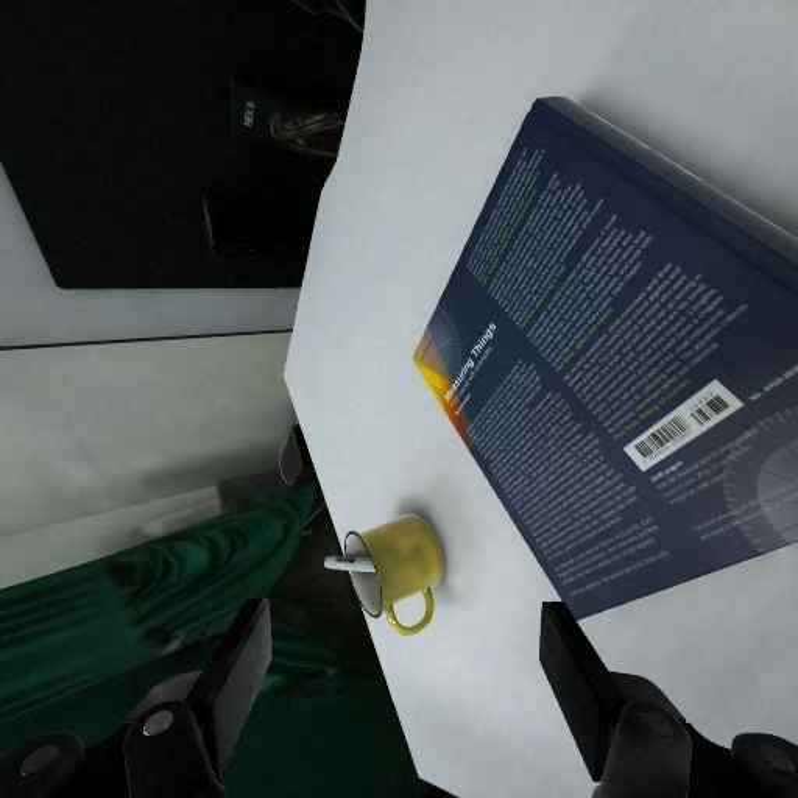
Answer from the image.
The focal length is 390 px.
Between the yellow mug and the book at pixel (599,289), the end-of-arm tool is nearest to the book.
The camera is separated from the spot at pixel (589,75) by 23.2 centimeters.
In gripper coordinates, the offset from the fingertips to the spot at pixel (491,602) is 9.1 centimeters right, 16.7 centimeters down and 23.2 centimeters forward.
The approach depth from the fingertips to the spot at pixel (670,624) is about 9.4 centimeters.
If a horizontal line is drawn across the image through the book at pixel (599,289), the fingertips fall below it.
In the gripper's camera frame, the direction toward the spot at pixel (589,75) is up.
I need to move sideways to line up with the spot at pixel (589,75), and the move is 11.2 centimeters right.
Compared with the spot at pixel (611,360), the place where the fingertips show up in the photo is lower.
